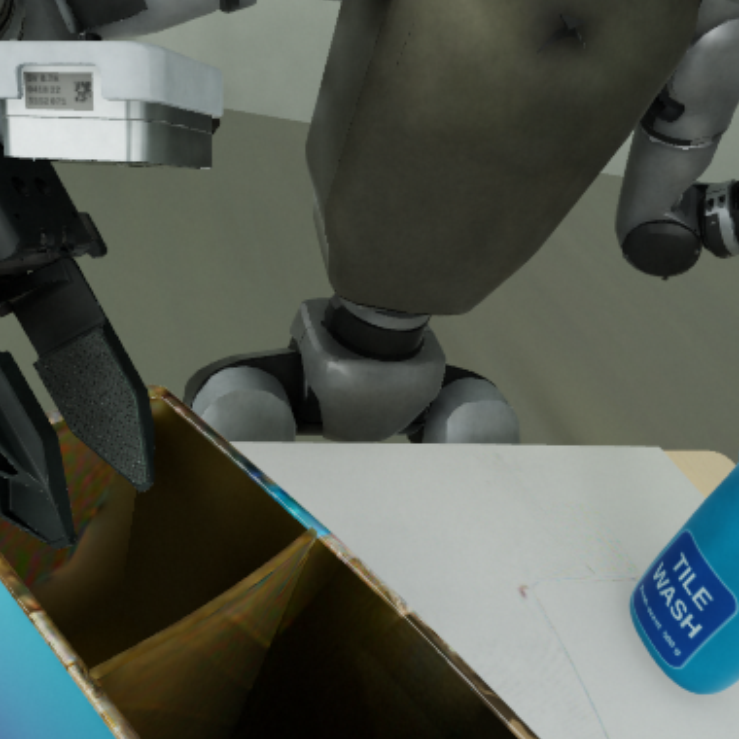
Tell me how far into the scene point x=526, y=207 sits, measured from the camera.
54.8 cm.
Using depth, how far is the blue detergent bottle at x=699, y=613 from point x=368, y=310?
33.1 cm.
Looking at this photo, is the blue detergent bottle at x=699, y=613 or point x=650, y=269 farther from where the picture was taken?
Point x=650, y=269.
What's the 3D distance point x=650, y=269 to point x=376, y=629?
51.5 cm.
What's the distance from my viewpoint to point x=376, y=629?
28.4 cm.
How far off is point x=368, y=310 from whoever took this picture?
63.8 cm.
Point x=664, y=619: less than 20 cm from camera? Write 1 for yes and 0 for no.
0
